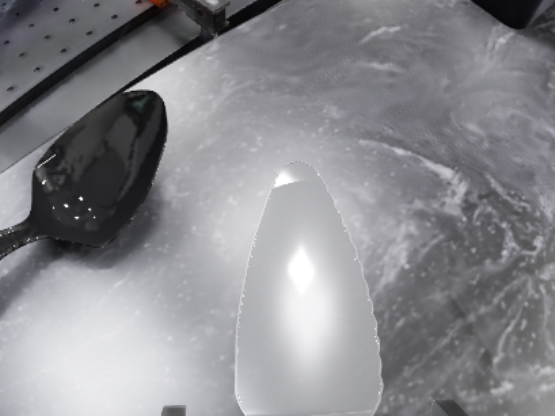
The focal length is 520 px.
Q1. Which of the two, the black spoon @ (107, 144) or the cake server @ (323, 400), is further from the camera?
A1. The black spoon lies farther out.

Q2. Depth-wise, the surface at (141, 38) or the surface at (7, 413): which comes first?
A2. The closer one is the surface at (7, 413).

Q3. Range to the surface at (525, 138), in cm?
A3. It's 27.6 centimeters away.

